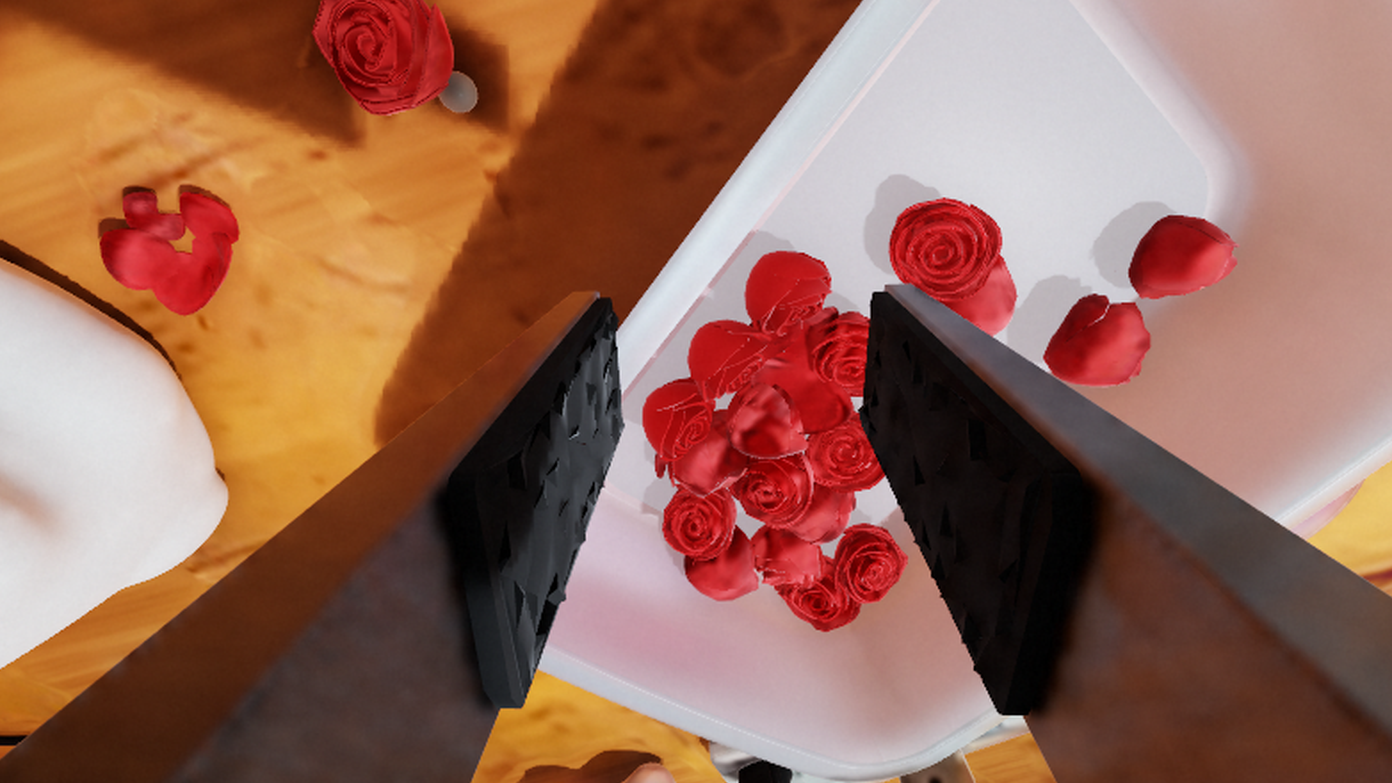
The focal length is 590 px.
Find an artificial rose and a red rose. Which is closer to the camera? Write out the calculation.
Artificial rose: at (771, 296), depth: about 18.1 cm
Red rose: at (693, 525), depth: about 23.6 cm
Comparison: 18.1 < 23.6
Closer: artificial rose
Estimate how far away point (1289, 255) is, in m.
0.194
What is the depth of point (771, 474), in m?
0.221
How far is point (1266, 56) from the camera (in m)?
0.155
